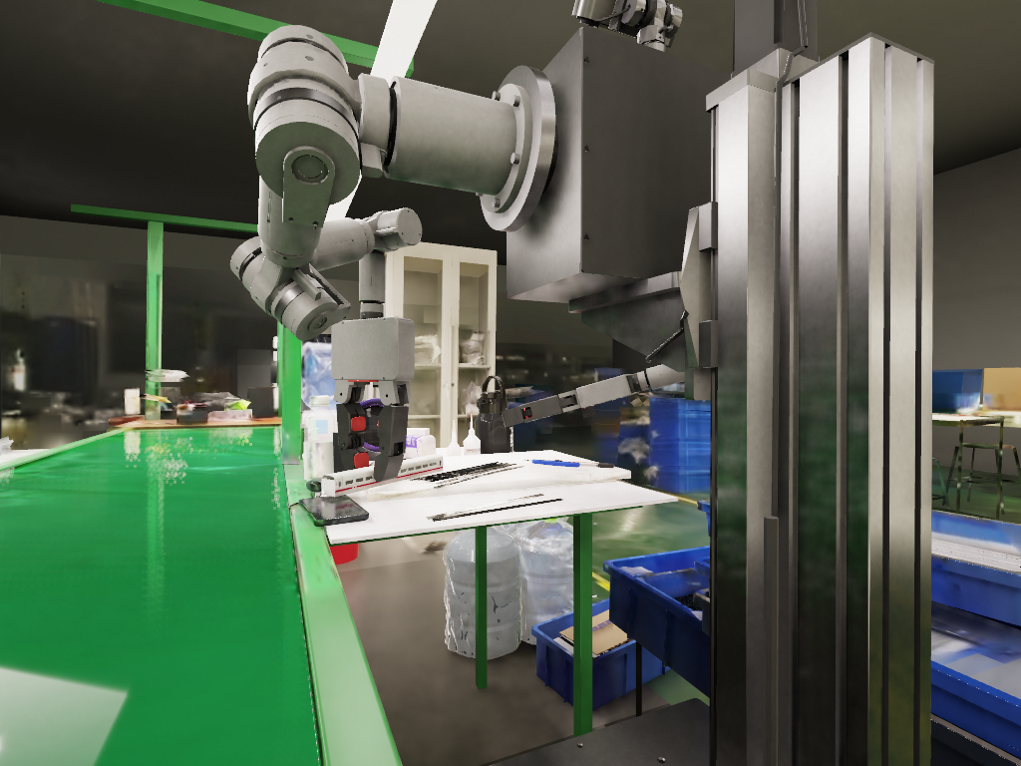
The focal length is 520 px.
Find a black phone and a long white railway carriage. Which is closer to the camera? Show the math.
Black phone: at (329, 515), depth: about 79.1 cm
Long white railway carriage: at (335, 488), depth: about 88.9 cm
Comparison: 79.1 < 88.9
Closer to the camera: black phone
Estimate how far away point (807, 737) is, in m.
0.42
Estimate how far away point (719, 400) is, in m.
0.46
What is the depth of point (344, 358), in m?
0.99
